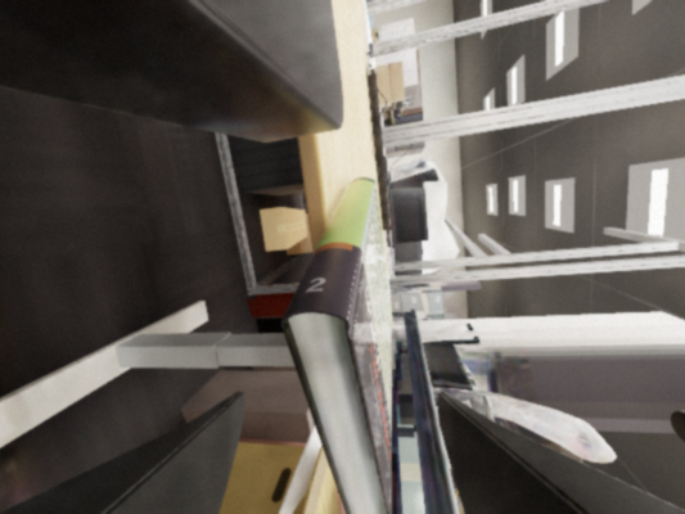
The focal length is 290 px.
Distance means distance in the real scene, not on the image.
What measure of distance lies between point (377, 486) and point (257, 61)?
0.23 meters

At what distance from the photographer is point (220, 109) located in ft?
0.15

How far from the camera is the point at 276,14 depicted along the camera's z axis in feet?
0.13

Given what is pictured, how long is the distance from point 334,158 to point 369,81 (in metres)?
0.60

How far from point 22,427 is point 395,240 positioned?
136.5 centimetres

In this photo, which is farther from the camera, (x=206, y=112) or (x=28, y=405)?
(x=28, y=405)

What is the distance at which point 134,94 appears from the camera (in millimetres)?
35

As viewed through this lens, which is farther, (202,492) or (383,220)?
(383,220)

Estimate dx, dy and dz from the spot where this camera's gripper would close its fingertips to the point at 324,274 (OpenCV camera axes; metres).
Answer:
(-0.009, -0.049, 0.037)

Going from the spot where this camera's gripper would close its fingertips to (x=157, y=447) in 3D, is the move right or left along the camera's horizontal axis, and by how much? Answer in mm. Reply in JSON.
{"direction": "left", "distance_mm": 44}

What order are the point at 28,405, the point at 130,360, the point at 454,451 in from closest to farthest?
the point at 454,451 < the point at 28,405 < the point at 130,360

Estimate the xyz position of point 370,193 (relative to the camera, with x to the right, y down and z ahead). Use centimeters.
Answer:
(2.7, -6.2, 28.1)

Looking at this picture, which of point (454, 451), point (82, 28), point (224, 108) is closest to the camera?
point (82, 28)

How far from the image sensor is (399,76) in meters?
1.61

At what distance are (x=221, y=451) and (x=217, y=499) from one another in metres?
0.01

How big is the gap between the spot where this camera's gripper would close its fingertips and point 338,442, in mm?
81

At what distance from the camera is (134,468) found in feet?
0.20

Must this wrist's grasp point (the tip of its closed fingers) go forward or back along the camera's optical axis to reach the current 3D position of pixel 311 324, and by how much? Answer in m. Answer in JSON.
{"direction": "forward", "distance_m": 0.020}

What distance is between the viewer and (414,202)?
4.846 feet

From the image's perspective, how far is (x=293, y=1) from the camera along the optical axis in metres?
0.05

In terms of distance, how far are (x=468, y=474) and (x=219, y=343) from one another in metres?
0.72

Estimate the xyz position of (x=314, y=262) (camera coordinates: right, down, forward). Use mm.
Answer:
(-16, 3, 163)

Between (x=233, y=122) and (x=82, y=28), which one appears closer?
(x=82, y=28)

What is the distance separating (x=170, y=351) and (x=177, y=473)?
772mm

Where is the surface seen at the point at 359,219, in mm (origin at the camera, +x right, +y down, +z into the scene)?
(12, -29, 215)

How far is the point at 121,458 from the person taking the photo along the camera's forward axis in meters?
0.06

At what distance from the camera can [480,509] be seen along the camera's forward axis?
0.08 m
